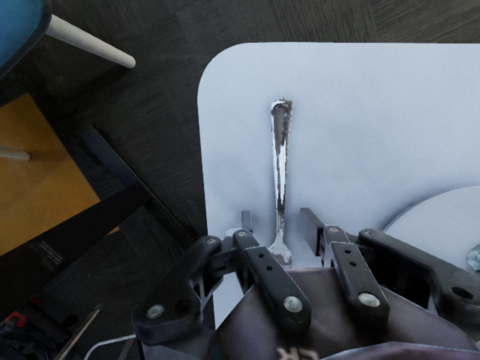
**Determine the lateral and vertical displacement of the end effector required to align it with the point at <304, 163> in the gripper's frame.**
right by 24 mm; up by 47 mm

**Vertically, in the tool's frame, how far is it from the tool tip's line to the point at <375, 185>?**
up by 27 mm

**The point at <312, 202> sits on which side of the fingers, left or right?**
right

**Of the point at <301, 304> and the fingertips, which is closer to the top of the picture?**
the fingertips

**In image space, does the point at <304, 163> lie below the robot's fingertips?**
no

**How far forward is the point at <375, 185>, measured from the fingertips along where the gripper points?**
5 mm

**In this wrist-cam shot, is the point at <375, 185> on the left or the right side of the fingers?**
right

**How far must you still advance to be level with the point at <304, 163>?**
6 mm

